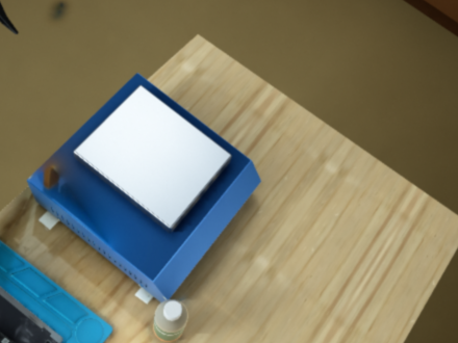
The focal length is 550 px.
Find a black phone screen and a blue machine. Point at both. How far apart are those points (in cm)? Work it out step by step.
Black phone screen: pixel (26, 332), depth ≈ 79.7 cm
Blue machine: pixel (148, 227), depth ≈ 80.0 cm
Gap in the image plane ≈ 23.3 cm
Depth gap = 80.0 − 79.7 = 0.3 cm
Straight-line distance = √(gap in the image plane² + depth gap²) = √(23.3² + 0.3²) = 23.3 cm
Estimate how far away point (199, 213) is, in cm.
82.3
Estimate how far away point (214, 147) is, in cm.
84.3
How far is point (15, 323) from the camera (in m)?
0.80
